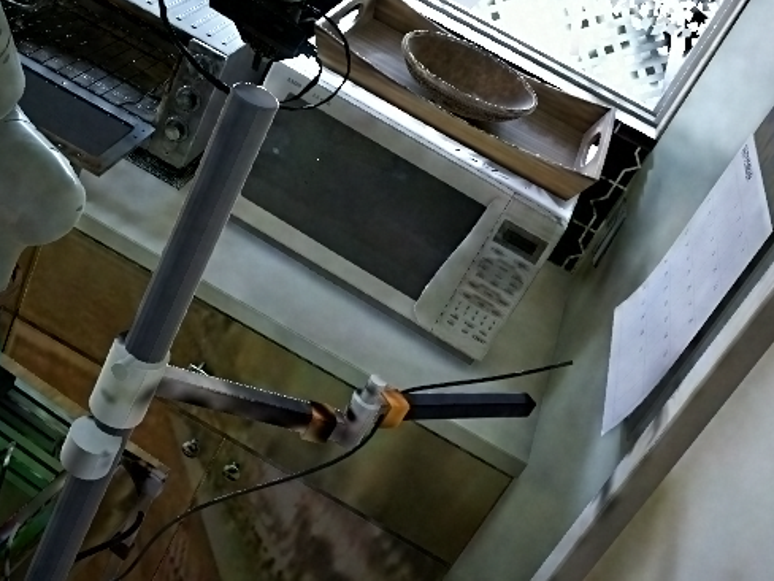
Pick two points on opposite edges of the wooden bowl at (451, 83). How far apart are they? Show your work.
Physical span ≈ 23.6 cm
Edges: (401, 47), (531, 112)
Apparent span = √((531 - 401)² + (112 - 47)²) = 145 px
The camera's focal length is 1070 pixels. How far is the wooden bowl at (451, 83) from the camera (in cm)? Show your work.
Distance = focal length × physical span / apparent span = 1070 × 23.6 / 145 = 174.2 cm
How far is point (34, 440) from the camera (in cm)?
145.9
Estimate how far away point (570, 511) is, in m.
1.244
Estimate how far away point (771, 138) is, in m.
1.212
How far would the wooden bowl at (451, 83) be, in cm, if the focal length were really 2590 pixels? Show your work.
Distance = focal length × physical span / apparent span = 2590 × 23.6 / 145 = 421.5 cm
